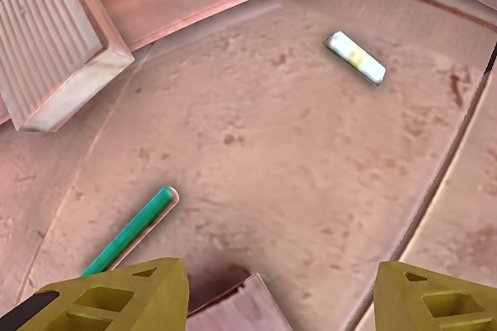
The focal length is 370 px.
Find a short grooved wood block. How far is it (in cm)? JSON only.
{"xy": [50, 32], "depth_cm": 16.0}
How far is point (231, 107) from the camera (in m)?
0.220
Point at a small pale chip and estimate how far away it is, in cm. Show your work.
Location: (362, 66)
Edge pixels: (329, 36), (382, 77)
Apparent size = √((382 − 329)² + (77 − 36)²) = 67 px
Actual size ≈ 4.0 cm
Depth = focal length × actual size / apparent size = 370 × 4.0 / 67 = 22.1 cm
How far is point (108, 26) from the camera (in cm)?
18.1
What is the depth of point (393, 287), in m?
0.074
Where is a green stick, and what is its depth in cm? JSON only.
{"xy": [118, 247], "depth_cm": 19.8}
